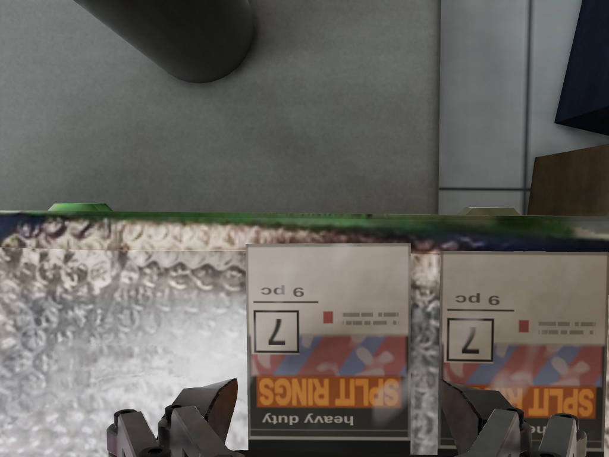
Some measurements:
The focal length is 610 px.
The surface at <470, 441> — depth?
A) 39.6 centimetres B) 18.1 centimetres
B
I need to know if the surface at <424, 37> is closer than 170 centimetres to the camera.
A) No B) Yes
B
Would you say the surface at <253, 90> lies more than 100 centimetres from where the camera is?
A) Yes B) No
B
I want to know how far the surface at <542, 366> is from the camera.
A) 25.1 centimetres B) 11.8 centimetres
A
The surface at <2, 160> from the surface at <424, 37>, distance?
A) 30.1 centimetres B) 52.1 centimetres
B
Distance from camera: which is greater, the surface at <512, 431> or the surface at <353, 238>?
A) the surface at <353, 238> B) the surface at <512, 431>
A
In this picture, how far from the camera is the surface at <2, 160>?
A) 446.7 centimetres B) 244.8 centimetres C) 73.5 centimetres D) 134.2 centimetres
C
